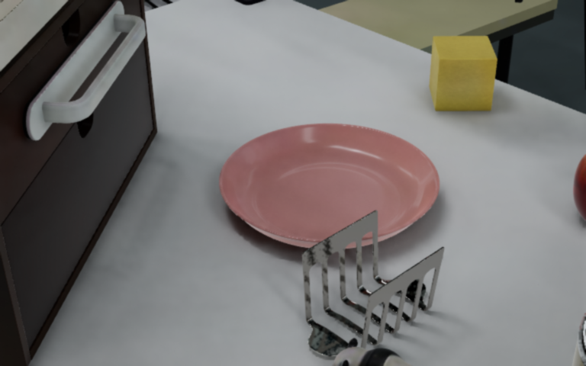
1. distance camera the pink plate seen at column 278, row 189
Reply in plain English.
About 841 millimeters from the camera.
2. Quick one: depth of the silver metal rack seen at column 330, row 245? Reply in plain English.
About 677 millimeters.
3. How far away does the yellow cube seen at column 465, row 76 sit from the point where this was shot? Reply in plain English.
Around 951 millimeters.
4. I'd like the distance from the camera to the spot at pixel column 66, row 80. Reply in plain English.
Its depth is about 677 millimeters.
5. Give me the depth of the spot at pixel column 572, row 267. Reply in plain English.
It's 747 millimeters away.
6. Give an estimate of the distance between the pink plate seen at column 278, row 189 and the yellow cube seen at column 465, row 76. Reply in plain English.
252 millimeters
